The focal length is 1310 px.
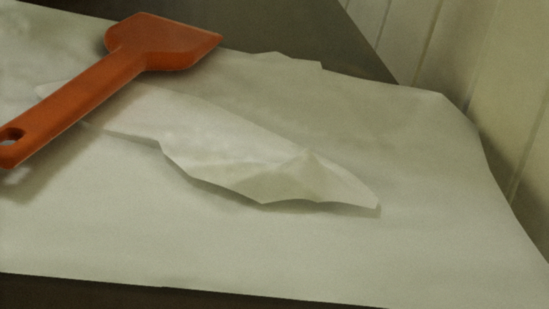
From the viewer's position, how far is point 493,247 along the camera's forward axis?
0.603 m

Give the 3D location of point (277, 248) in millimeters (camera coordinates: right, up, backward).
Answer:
(1, -39, -547)

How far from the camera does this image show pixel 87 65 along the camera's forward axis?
0.684 meters

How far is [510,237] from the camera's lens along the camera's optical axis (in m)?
0.618

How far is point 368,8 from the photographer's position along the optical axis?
94.5 centimetres

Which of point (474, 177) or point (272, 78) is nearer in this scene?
point (474, 177)

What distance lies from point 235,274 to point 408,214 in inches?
4.89

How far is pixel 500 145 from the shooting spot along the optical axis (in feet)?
2.348

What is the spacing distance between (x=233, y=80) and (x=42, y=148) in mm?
167

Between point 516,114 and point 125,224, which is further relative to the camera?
point 516,114

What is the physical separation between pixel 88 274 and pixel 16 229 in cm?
3.8

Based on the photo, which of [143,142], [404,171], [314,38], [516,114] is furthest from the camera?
[314,38]

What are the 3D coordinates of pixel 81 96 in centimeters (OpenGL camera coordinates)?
(-9.0, 2.7, -61.1)

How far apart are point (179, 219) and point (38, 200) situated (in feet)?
0.193

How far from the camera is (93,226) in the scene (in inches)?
20.60

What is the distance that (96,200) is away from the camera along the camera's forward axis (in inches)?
21.44

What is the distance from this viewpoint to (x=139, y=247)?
518mm
